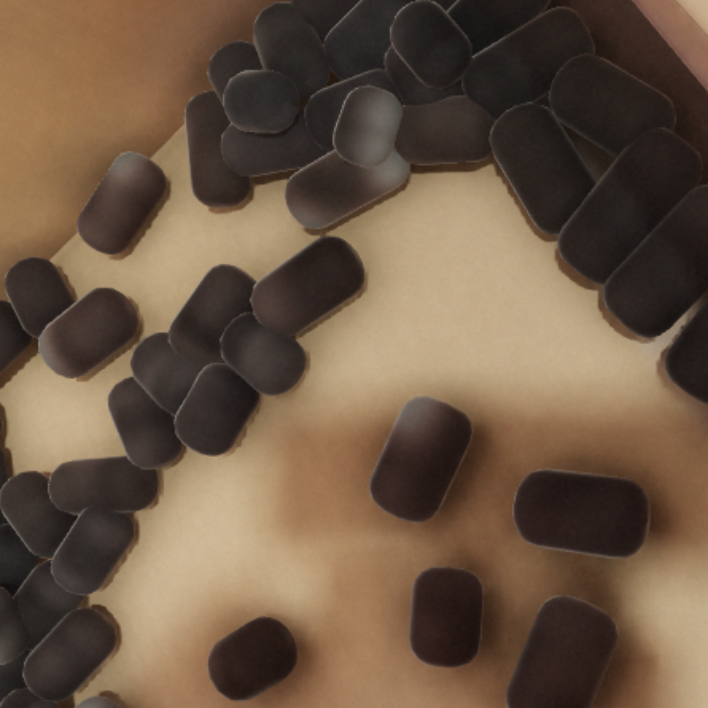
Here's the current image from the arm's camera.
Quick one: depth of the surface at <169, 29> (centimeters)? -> 26.0 centimeters
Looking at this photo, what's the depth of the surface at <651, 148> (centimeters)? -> 21.0 centimeters
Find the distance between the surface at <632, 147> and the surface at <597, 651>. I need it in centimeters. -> 9.8 centimeters
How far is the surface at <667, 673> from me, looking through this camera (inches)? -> 8.3 inches
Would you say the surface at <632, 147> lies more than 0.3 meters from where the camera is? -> no
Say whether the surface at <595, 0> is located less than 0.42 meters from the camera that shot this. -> yes
